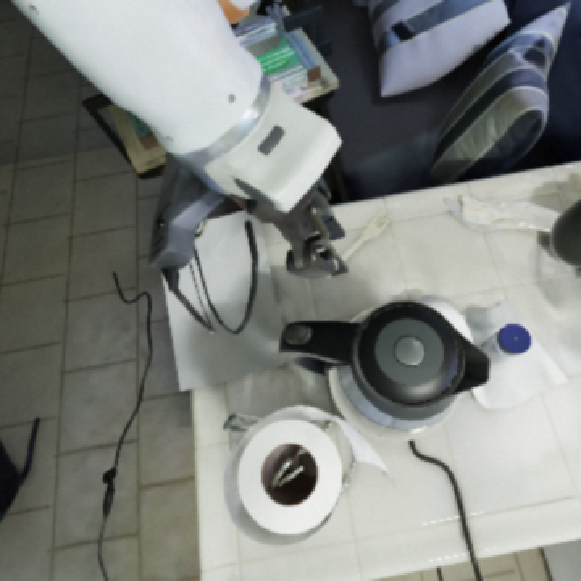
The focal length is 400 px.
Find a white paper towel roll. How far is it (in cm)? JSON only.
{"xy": [242, 484], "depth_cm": 29.5}
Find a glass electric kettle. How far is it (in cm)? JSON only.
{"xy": [380, 380], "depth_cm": 36.0}
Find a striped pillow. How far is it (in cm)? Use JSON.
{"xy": [509, 89], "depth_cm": 94.4}
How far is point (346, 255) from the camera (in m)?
0.666
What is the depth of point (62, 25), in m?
0.189
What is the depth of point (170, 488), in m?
1.409
